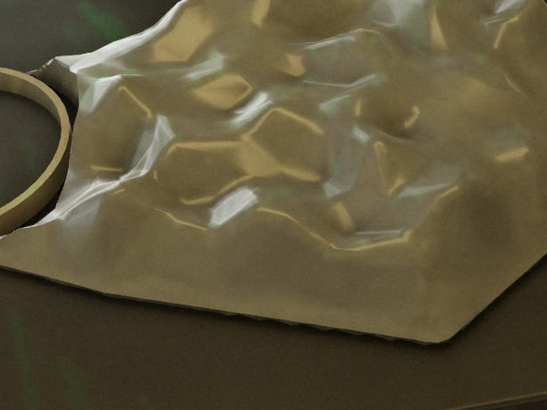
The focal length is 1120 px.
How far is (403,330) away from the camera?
18.2 centimetres

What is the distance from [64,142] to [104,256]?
0.03 m

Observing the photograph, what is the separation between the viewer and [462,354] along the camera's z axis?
0.18 meters

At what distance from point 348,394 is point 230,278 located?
0.03 m

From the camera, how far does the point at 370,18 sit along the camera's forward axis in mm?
232

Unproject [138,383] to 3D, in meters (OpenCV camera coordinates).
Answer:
(-0.022, 0.029, 0.180)

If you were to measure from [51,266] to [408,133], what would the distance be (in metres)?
0.07

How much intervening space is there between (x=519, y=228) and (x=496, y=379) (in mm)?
29

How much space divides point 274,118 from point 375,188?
24mm

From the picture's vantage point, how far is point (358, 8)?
0.770 feet

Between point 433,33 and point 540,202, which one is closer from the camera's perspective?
point 540,202

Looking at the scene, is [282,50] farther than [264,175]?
Yes

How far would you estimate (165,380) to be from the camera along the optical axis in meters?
0.18

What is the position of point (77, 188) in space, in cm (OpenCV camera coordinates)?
(-3.6, -0.3, 20.5)

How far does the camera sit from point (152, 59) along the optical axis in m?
0.22

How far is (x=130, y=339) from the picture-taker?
0.611 ft

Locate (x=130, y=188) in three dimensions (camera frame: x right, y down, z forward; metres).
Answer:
(-0.024, -0.003, 0.191)

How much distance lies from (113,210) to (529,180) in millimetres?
71

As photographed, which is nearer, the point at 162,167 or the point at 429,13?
the point at 162,167

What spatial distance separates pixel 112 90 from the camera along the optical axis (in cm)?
20.7

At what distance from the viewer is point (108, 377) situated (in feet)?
0.59
